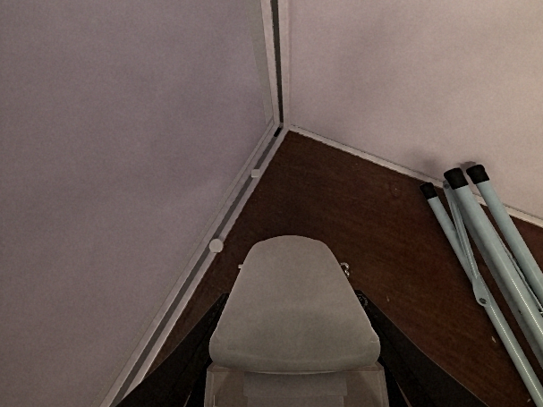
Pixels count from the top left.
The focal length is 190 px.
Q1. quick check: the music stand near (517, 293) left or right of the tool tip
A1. Right, I think.

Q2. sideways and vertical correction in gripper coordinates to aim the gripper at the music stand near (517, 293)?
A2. Shift 224 millimetres right and 83 millimetres down.

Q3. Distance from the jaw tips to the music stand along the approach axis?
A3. I'd say 67 millimetres.

